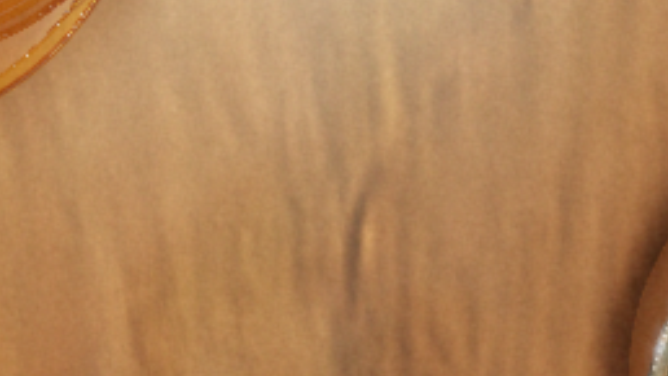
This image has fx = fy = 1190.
Question: Guess how far the surface at (177, 71) is from the lens.
Answer: Along the camera's viewing axis, the surface at (177, 71) is 19.9 cm out.

Question: the depth at the surface at (519, 11)?
Answer: Looking through the camera, the surface at (519, 11) is about 19.9 cm away.

Question: Estimate the distance that separates the surface at (358, 268) and the surface at (589, 322).
Answer: From the surface at (358, 268) to the surface at (589, 322) it is 4.4 cm.

Question: Report the depth value at the surface at (309, 102).
Answer: The surface at (309, 102) sits 20.1 cm from the camera.

Question: Taking depth into account, what's the distance between the surface at (177, 71) and the surface at (594, 226)?
Answer: The surface at (177, 71) and the surface at (594, 226) are 7.8 cm apart.

Question: I need the actual distance from the surface at (519, 11) to the surface at (340, 291), not the on-screen one.
Answer: The real-world distance between the surface at (519, 11) and the surface at (340, 291) is approximately 5.8 cm.

Question: distance camera the surface at (594, 226)
Answer: From the lens, the surface at (594, 226) is about 21.0 cm away.

